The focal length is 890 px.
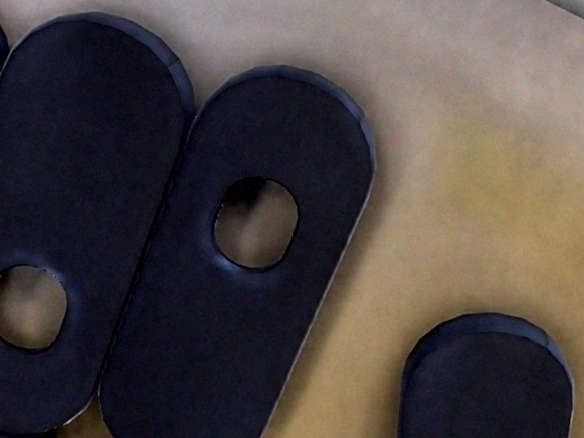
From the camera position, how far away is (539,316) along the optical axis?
0.331ft

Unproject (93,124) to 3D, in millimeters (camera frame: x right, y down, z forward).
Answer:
(-20, -10, 93)

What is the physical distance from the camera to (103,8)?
0.310ft

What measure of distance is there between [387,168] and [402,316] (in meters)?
0.018

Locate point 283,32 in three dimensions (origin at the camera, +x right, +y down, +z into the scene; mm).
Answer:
(-1, -19, 93)

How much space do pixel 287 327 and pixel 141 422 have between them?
21 mm

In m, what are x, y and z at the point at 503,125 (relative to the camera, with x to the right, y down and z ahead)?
(0.023, -0.010, 0.094)

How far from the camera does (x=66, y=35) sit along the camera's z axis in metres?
0.090

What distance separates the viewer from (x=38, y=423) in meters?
0.105

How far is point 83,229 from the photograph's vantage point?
97 millimetres

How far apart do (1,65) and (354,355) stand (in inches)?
1.95

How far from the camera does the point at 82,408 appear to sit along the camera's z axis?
0.105 meters

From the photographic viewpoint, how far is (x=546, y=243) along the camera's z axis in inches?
3.86

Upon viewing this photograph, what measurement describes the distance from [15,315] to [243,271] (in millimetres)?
29

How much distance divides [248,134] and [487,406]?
0.041 metres

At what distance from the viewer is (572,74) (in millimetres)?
92

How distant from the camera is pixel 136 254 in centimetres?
9.8

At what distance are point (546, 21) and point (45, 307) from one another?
6.4cm
